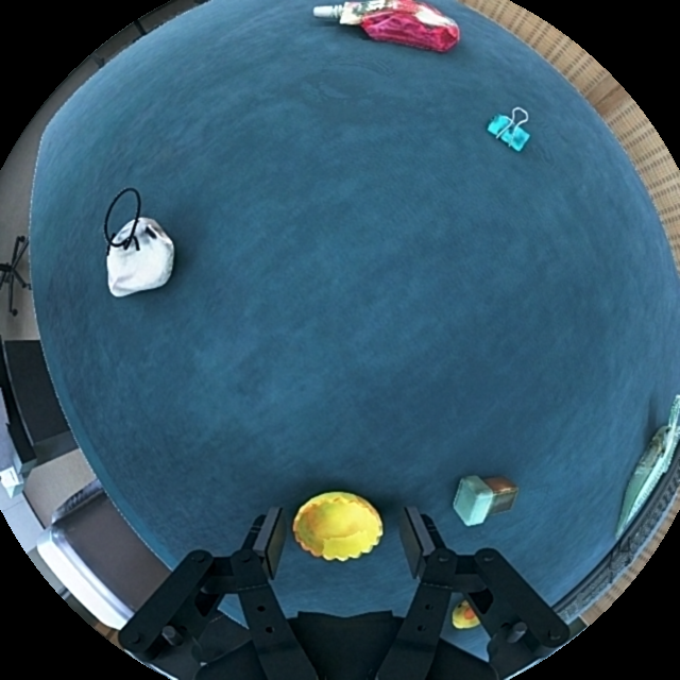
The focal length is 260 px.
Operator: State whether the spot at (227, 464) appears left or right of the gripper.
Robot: left
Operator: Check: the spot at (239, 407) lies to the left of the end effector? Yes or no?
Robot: yes
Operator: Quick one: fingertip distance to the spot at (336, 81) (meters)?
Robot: 0.286 meters
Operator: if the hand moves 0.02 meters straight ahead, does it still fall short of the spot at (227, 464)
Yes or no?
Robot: no
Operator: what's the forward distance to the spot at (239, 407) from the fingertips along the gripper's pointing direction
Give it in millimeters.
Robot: 10 millimeters
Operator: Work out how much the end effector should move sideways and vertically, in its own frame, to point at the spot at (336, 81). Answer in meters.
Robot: left 0.004 meters, up 0.286 meters
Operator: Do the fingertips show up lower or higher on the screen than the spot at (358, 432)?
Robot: lower
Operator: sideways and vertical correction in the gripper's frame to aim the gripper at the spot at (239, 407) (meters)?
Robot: left 0.054 meters, up 0.063 meters
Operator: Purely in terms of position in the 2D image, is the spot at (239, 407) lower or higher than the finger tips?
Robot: higher
